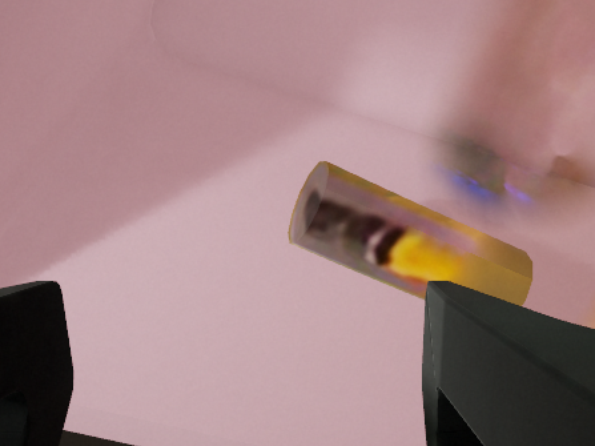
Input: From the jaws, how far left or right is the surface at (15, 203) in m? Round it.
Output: 0.18 left
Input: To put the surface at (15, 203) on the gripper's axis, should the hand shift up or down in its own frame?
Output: down
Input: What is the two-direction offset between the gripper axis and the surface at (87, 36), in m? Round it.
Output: 0.14 left, then 0.05 down
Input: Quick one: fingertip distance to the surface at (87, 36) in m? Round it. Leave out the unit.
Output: 0.45
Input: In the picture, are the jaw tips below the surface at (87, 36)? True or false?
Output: true
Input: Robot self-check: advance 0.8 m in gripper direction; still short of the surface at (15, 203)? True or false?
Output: false
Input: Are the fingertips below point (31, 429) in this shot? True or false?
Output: false
